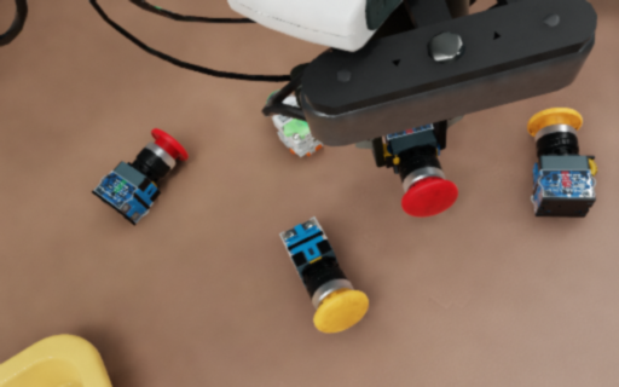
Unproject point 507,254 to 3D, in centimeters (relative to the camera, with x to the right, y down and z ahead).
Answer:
(14.4, 4.5, 39.5)

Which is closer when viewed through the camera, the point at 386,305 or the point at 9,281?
the point at 386,305

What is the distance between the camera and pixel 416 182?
0.368 meters

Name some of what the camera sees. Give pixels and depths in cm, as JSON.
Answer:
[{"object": "red button", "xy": [127, 179], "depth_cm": 45.0}, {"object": "yellow button", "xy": [551, 183], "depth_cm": 38.5}]

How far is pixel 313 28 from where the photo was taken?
202 millimetres

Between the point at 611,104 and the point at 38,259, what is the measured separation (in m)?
0.497

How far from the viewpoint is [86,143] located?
521mm

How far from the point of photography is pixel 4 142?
21.26 inches

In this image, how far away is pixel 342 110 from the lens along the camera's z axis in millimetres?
216

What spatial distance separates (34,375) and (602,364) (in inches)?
15.09

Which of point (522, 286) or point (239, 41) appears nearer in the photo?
point (522, 286)

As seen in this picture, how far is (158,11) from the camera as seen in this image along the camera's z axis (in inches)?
9.57

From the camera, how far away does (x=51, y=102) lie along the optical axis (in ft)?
1.832

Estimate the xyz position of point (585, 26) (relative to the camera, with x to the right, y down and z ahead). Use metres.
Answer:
(0.107, -0.065, 0.210)

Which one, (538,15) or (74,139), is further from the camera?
(74,139)

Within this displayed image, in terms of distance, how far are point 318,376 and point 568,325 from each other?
6.77 inches

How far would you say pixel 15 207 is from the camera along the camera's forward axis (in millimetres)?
494

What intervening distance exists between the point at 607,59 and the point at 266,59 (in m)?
0.310
